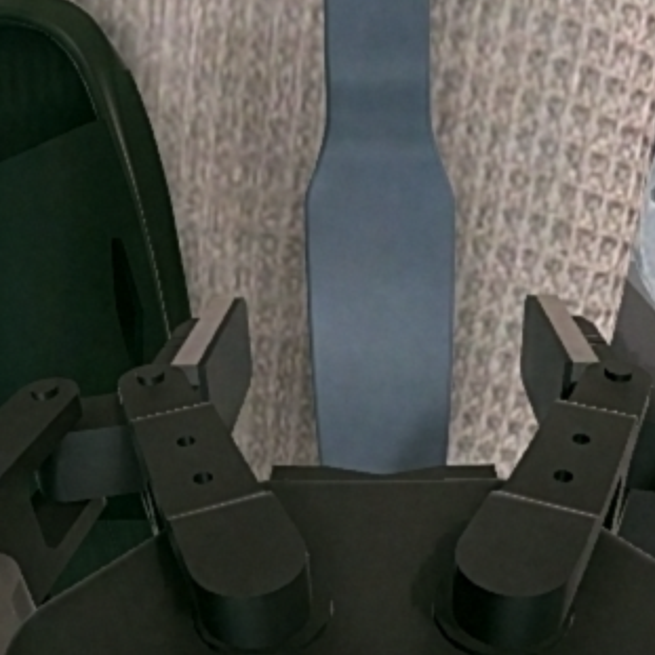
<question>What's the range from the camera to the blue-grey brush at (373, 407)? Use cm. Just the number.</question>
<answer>19.1</answer>
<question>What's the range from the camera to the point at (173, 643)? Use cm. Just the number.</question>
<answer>6.5</answer>
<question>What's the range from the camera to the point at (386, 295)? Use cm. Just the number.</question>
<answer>17.7</answer>
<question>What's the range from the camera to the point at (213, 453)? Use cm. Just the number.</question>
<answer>8.7</answer>
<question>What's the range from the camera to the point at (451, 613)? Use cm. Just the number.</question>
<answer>6.7</answer>
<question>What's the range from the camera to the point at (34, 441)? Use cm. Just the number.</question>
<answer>10.0</answer>
